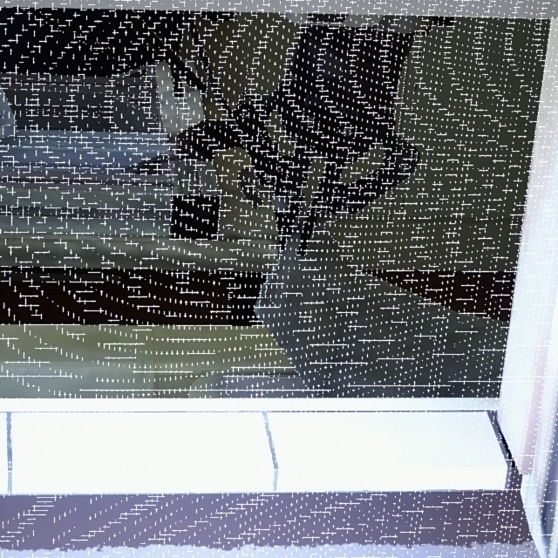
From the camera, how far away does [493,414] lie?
92.5 cm

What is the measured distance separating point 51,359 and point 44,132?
1.038 ft

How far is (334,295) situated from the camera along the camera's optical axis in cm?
150.8

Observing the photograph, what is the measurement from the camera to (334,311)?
149.8cm

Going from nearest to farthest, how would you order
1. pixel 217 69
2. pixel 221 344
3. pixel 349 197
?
pixel 349 197
pixel 221 344
pixel 217 69

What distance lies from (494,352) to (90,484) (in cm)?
71.2

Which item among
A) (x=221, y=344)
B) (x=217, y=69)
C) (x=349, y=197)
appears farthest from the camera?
(x=217, y=69)

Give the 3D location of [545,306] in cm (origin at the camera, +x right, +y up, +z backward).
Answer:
(10.8, -1.1, -84.6)

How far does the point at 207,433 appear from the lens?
2.919ft

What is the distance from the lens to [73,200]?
65.15 inches

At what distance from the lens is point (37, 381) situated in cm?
148.6

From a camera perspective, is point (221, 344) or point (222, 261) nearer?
point (221, 344)

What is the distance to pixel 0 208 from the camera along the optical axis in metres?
1.666

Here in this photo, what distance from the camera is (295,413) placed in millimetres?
908

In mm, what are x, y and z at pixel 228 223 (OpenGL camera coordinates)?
(-41, 45, -1707)

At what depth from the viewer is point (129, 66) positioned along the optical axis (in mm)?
1911

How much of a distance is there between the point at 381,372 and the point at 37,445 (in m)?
0.625

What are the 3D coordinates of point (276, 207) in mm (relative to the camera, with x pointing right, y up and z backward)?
(-1, 49, -1433)

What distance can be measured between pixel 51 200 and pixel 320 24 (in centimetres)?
41.1

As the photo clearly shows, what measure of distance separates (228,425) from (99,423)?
0.181 ft

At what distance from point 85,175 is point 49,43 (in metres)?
0.256

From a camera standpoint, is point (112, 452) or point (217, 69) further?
point (217, 69)

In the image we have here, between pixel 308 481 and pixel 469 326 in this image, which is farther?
pixel 469 326
